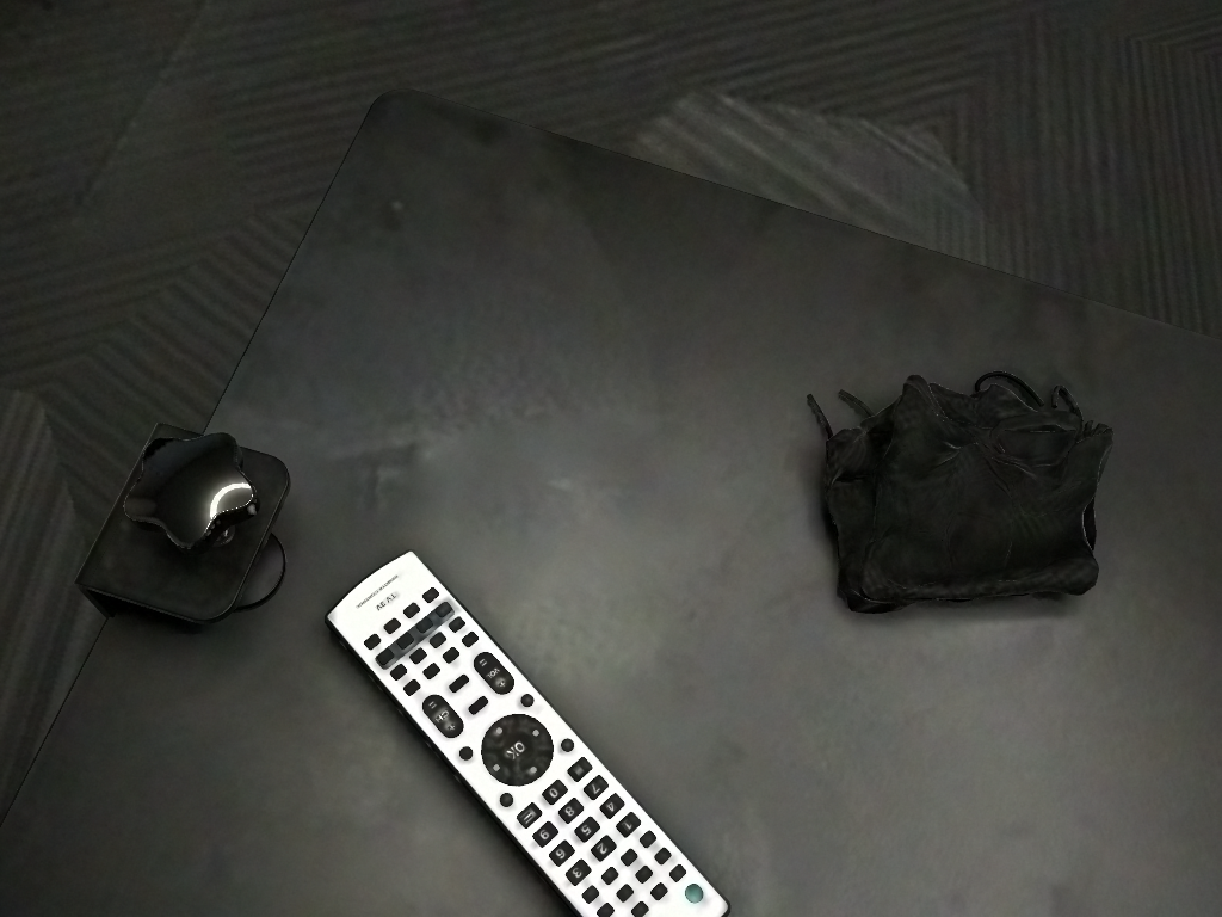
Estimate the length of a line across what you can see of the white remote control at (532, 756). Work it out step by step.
True size ~ 4.9 cm
Edge pixels: (479, 805), (570, 724)
Size in the image = sqrt((570 - 479)**2 + (805 - 724)**2) = 122 px
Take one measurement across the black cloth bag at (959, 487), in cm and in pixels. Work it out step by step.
True size ~ 12.6 cm
Edge pixels: (825, 500), (1101, 475)
Size in the image = sqrt((1101 - 825)**2 + (500 - 475)**2) = 277 px
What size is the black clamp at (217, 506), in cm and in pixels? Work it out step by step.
True size ~ 7.8 cm
Edge pixels: (162, 612), (248, 448)
Size in the image = sqrt((248 - 162)**2 + (612 - 448)**2) = 185 px
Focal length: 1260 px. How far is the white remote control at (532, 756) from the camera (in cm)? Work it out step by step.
Depth = focal length * true size / size in the image = 1260 * 4.9 / 122 = 50.6 cm
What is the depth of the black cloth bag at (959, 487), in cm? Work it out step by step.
Depth = focal length * true size / size in the image = 1260 * 12.6 / 277 = 57.3 cm
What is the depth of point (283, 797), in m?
0.522
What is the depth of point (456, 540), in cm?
57.6
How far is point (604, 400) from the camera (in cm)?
61.3
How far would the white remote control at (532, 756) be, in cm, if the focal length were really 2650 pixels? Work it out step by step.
Depth = focal length * true size / size in the image = 2650 * 4.9 / 122 = 106.4 cm
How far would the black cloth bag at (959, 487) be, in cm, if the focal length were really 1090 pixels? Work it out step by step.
Depth = focal length * true size / size in the image = 1090 * 12.6 / 277 = 49.6 cm
